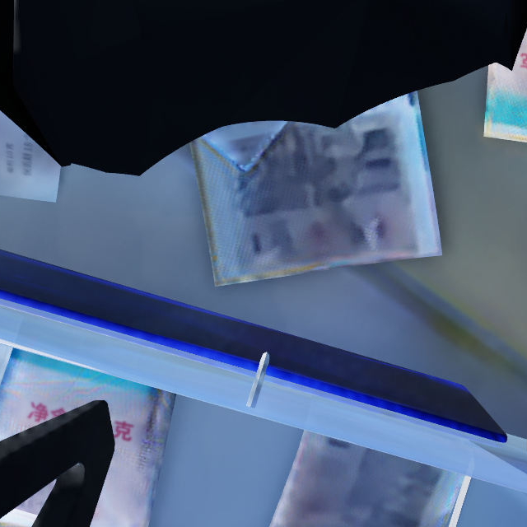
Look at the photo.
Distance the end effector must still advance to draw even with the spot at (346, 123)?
approx. 16 cm
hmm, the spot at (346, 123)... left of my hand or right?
right
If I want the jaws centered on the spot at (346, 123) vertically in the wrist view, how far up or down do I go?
5 cm up
